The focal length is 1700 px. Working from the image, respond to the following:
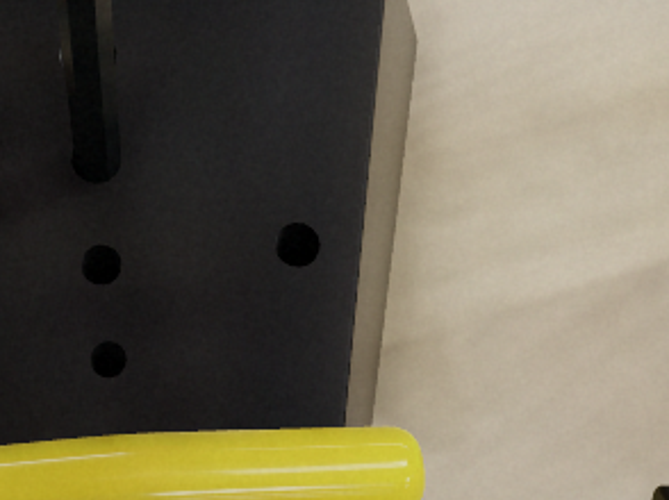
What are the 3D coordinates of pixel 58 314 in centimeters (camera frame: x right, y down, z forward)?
(-5.3, 1.3, 32.5)

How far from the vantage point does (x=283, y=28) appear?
13.59 inches

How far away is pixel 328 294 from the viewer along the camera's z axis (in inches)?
13.09

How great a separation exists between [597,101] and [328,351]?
0.348 feet

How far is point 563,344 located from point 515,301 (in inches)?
0.54

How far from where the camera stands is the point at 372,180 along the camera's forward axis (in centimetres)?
34.4

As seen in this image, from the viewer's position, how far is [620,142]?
1.291ft

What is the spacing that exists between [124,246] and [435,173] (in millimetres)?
86

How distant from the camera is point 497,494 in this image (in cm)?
35.6

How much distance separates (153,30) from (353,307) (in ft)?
0.228

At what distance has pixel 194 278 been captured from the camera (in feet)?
1.083

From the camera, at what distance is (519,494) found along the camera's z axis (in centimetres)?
35.7

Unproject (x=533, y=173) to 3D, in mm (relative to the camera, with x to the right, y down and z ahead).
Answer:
(45, -17, 388)

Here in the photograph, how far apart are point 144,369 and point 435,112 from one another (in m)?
0.105

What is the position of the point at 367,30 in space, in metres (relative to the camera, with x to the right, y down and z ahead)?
(0.007, -0.045, 0.347)

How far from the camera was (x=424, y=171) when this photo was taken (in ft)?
1.266

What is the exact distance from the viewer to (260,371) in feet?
1.073
